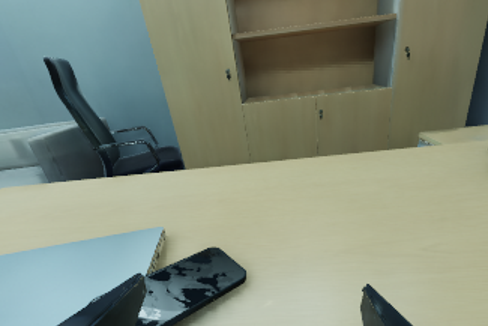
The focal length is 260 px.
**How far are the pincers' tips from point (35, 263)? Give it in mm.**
438

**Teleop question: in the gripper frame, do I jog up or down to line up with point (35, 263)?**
down

